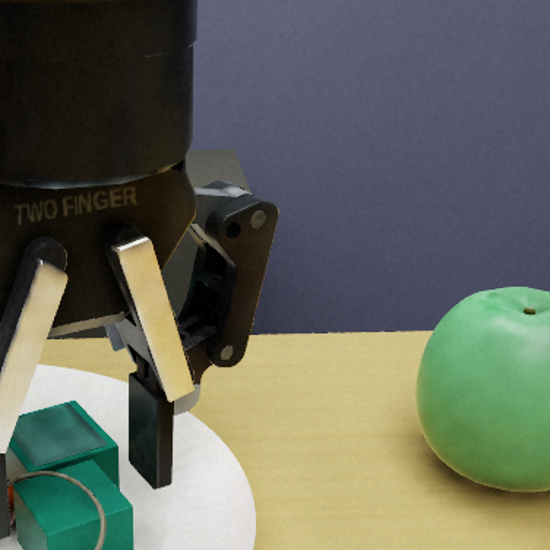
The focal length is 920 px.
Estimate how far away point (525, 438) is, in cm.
34.0
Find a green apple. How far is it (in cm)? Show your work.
Location: (534, 408)
Edge pixels: (519, 286), (519, 491)
Apparent size = 491 - 286 = 205 px
Real size: about 8.1 cm
Distance from the camera = focal length * real size / apparent size = 920 * 8.1 / 205 = 36.4 cm
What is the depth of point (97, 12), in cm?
21.8
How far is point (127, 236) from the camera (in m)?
0.27
